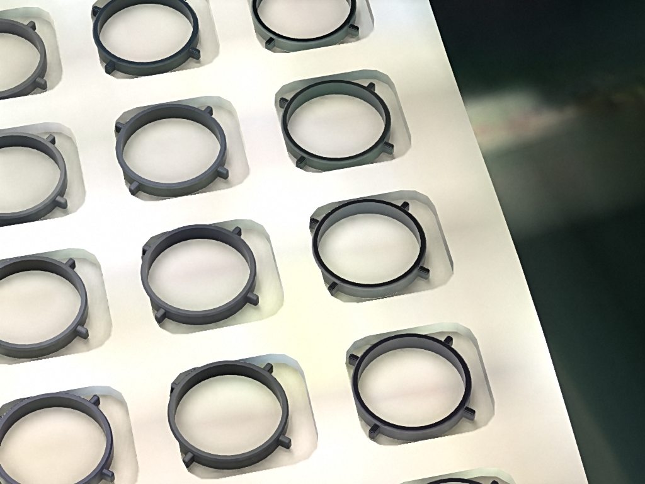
Query: Let me know the depth of the point at x=190, y=29. Give it in cm.
Result: 99 centimeters
Query: Give me the range from the camera to the point at x=310, y=339. Give it in cm.
Result: 88 centimeters
Query: What's the straight distance from the point at x=310, y=339 over to the point at x=92, y=344? Give it in cm.
Result: 9 centimeters
Query: Need depth of the point at x=92, y=344 from the camera. Give it in cm.
Result: 89 centimeters
Query: Say the depth of the point at x=423, y=101. Give it in cm.
Result: 96 centimeters
Query: Now find how far the point at x=423, y=101 is from the point at x=190, y=29. Give it in cm.
Result: 11 centimeters
